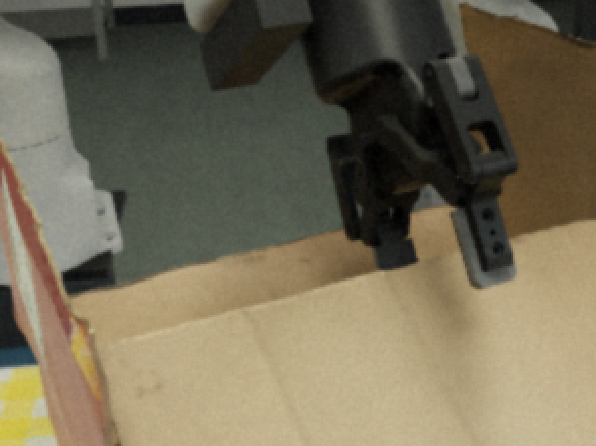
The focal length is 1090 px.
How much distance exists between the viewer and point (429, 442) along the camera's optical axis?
0.521 m

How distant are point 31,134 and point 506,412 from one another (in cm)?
66.5

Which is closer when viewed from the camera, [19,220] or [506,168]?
[506,168]

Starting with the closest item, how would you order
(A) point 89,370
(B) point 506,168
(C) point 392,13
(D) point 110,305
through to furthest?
(A) point 89,370, (B) point 506,168, (C) point 392,13, (D) point 110,305

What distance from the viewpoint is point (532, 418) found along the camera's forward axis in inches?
21.20

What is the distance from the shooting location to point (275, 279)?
73.6 centimetres

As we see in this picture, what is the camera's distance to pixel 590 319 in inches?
23.02

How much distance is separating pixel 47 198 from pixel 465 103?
2.274 ft

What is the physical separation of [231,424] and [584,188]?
0.295m

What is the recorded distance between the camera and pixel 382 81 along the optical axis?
53.5cm

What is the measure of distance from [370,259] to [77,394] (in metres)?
0.335

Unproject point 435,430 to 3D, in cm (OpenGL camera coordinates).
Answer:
(6.6, -10.0, -52.6)

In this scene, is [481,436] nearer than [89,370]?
No

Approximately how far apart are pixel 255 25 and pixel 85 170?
0.689m

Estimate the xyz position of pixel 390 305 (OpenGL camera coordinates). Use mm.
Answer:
(48, -43, -568)

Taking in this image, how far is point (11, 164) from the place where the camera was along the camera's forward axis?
1.726 ft

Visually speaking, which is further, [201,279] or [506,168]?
[201,279]

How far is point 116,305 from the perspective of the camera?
0.713m

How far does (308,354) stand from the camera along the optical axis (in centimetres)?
54.1

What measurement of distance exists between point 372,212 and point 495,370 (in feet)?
0.338

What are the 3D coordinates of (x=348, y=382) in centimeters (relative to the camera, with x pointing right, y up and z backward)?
(2.5, -7.8, -53.5)

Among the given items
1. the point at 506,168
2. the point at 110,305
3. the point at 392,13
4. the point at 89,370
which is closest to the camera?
the point at 89,370

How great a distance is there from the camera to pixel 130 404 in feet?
1.673
